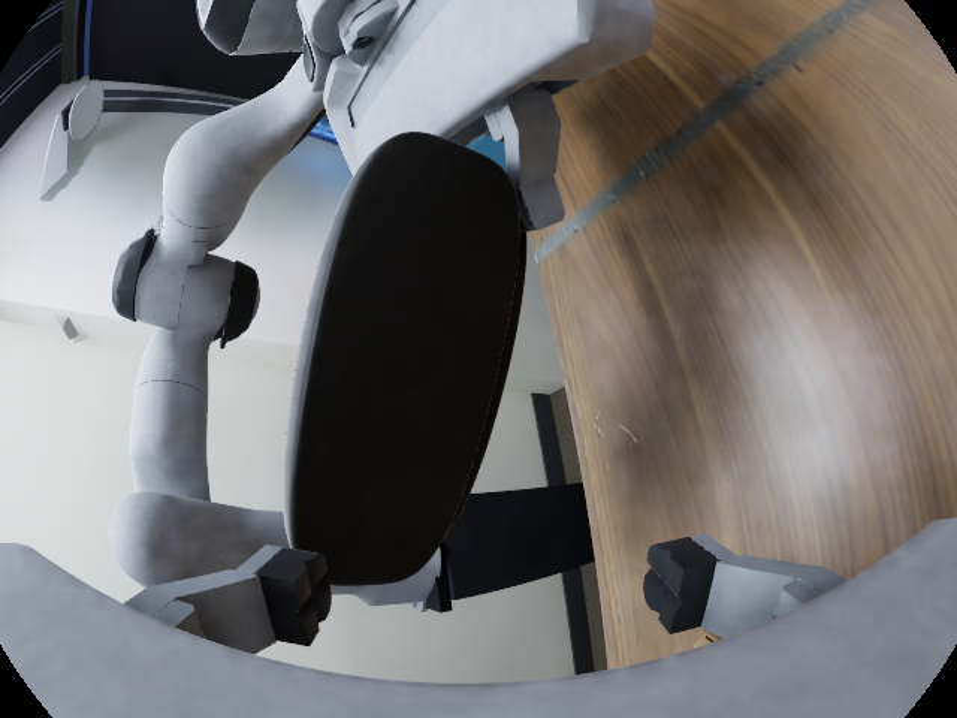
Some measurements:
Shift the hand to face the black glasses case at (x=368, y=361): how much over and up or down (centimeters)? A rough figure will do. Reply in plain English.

It needs 3 cm to the left and 5 cm up.

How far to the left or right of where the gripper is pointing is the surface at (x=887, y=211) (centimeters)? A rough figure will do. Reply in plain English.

It's 22 cm to the right.

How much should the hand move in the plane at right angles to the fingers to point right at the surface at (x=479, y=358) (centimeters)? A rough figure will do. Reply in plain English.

I'd say 0 cm to the left and 5 cm up.

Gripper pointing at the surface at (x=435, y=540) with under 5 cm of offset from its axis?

yes

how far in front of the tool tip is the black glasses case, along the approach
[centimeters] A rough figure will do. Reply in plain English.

Around 2 cm to go.

